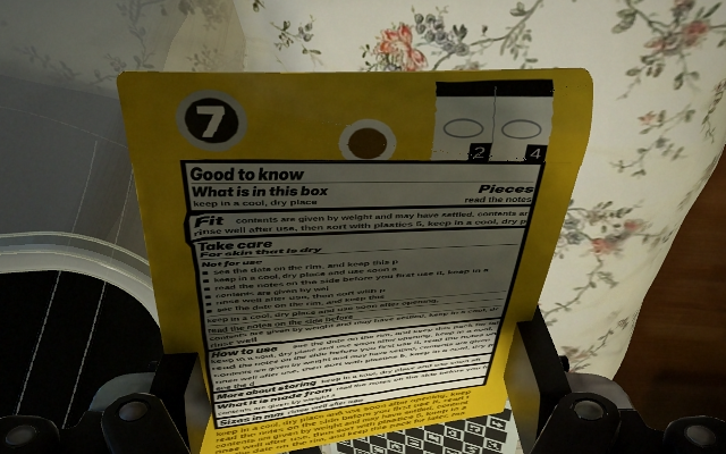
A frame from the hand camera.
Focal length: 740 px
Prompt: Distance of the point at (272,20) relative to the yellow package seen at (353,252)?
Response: Straight line: 34.3 cm.

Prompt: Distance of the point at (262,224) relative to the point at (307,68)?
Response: Straight line: 34.8 cm.

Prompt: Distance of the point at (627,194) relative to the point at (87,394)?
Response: Straight line: 37.2 cm.

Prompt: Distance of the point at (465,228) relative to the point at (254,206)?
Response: Straight line: 3.9 cm.

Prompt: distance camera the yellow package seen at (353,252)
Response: I'd say 14.0 cm.

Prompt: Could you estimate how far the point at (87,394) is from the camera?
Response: Estimated at 38.5 cm.

